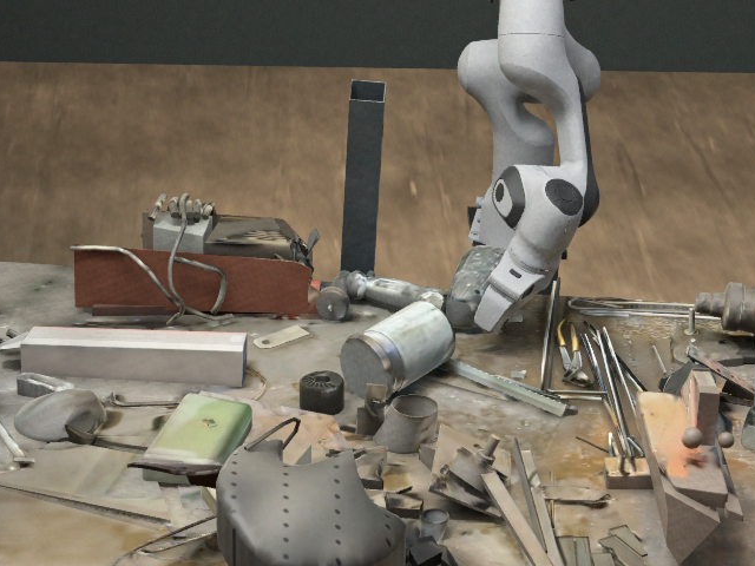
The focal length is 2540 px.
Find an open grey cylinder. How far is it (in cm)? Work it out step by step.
Position in the image: (412, 413)
Edges: (396, 452), (425, 396)
Apparent size = sqrt((425 - 396)^2 + (452 - 396)^2) = 63 px
Physical size: about 10.1 cm
Distance from the camera = focal length * physical size / apparent size = 2540 * 10.1 / 63 = 407.2 cm
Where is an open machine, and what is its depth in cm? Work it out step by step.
Position in the image: (250, 260)
Edges: (74, 261), (312, 255)
Apparent size = sqrt((312 - 74)^2 + (261 - 255)^2) = 238 px
Physical size: about 39.9 cm
Distance from the camera = focal length * physical size / apparent size = 2540 * 39.9 / 238 = 425.8 cm
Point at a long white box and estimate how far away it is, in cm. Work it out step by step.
Position in the image: (112, 354)
Edges: (21, 352), (246, 359)
Apparent size = sqrt((246 - 21)^2 + (359 - 352)^2) = 225 px
Physical size: about 35.8 cm
Distance from the camera = focal length * physical size / apparent size = 2540 * 35.8 / 225 = 404.1 cm
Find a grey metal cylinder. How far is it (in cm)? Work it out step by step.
Position in the image: (407, 333)
Edges: (344, 379), (451, 324)
Apparent size = sqrt((451 - 344)^2 + (379 - 324)^2) = 120 px
Physical size: about 19.6 cm
Distance from the camera = focal length * physical size / apparent size = 2540 * 19.6 / 120 = 414.9 cm
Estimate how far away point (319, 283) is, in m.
4.362
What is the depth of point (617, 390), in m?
4.065
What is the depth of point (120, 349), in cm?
402.3
